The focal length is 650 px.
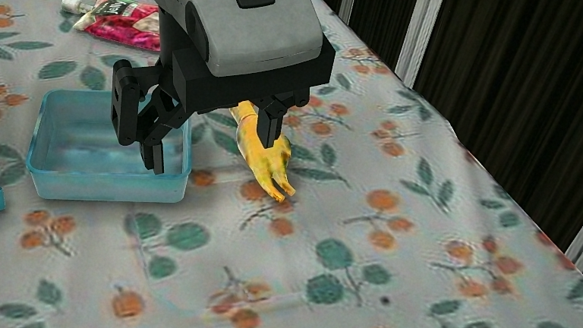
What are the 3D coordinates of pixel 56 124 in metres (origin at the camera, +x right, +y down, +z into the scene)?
(-0.228, -0.039, 0.634)

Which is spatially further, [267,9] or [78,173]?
[78,173]

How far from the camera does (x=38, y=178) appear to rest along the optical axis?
0.542 meters

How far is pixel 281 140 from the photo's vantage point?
0.625 metres

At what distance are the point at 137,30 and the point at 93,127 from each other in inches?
6.53

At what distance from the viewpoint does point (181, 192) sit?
1.892ft

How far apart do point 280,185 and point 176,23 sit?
25.2 centimetres

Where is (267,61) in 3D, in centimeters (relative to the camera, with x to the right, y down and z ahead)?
(-1.3, -5.5, 34.8)

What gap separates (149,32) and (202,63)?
42.6 centimetres

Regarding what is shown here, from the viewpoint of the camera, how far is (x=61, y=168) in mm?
595

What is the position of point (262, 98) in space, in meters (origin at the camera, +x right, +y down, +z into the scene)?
(-0.021, -0.048, 0.478)

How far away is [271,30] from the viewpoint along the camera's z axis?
0.346 m

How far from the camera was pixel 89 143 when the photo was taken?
2.050ft

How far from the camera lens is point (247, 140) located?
24.63 inches

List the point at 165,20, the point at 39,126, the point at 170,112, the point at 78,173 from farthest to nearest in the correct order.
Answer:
the point at 39,126 > the point at 78,173 > the point at 170,112 > the point at 165,20

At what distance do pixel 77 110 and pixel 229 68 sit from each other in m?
0.338

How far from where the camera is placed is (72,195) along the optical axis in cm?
56.2

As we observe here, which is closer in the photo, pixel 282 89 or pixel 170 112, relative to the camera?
pixel 282 89

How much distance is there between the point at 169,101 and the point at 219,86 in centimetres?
12.3

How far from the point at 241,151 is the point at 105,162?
127 millimetres

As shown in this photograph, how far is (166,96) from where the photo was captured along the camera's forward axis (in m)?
0.476

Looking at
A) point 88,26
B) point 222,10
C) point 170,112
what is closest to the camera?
point 222,10

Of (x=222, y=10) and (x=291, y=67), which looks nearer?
(x=222, y=10)
